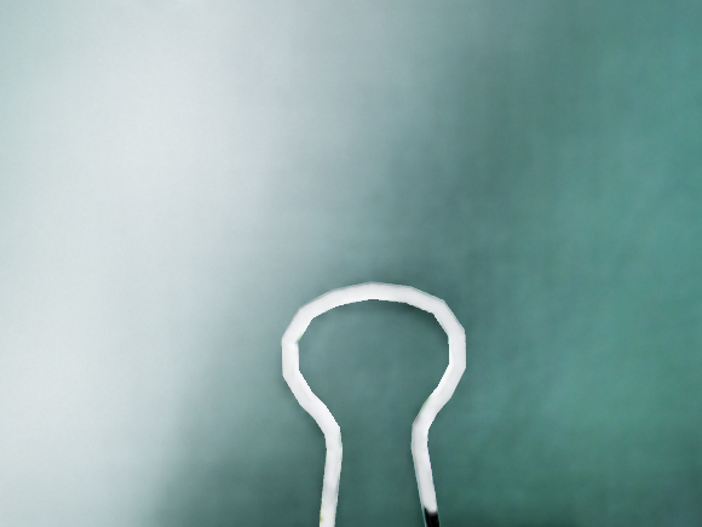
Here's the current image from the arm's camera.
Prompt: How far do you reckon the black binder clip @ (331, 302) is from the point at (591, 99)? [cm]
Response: ~3.7 centimetres

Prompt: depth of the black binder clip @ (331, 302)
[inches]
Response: ~4.0 inches

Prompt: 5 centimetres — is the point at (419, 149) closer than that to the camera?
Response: No

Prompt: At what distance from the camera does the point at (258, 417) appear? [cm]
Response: ~10.7 centimetres

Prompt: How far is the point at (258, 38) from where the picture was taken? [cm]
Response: ~9.4 centimetres

